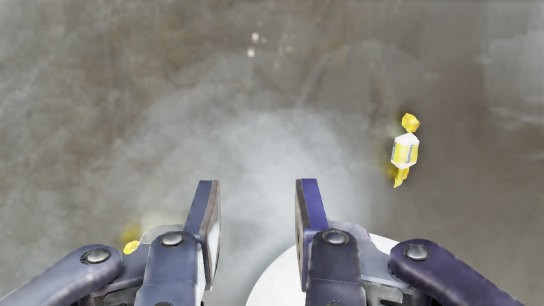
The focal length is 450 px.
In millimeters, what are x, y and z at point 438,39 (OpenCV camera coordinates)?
(108, -74, 291)

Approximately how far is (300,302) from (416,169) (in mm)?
150

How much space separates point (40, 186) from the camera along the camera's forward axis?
0.22 metres

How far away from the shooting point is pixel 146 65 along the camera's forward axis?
22.2 centimetres

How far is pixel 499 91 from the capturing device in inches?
13.13

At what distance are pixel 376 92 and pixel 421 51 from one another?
39mm

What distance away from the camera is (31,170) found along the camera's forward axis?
21.9 centimetres

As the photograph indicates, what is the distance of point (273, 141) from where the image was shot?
26.9 centimetres

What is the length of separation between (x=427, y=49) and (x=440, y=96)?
0.125ft

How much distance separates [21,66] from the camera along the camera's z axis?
0.20 m

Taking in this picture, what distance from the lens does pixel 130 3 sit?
0.686ft

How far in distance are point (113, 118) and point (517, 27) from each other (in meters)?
0.28

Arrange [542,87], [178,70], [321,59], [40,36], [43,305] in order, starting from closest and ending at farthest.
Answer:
[43,305], [40,36], [178,70], [321,59], [542,87]

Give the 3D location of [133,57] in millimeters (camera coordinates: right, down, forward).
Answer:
(-67, -46, 218)

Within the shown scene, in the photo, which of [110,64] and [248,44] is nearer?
[110,64]

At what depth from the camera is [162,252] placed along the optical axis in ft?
0.36

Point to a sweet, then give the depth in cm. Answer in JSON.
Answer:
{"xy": [404, 146], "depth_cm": 29.8}

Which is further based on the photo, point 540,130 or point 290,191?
point 540,130
